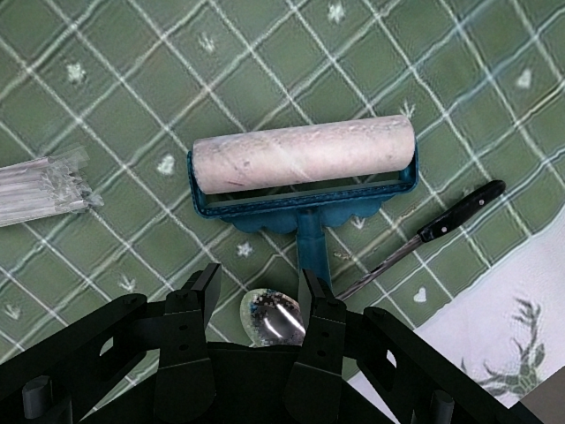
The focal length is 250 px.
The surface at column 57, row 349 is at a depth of 7 cm.
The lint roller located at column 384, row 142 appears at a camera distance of 18 cm.
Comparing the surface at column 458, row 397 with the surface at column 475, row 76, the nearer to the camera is the surface at column 458, row 397.
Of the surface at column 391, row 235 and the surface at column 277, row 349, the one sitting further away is the surface at column 391, row 235.
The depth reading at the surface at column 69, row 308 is 23 cm.
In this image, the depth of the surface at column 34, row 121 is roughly 20 cm.
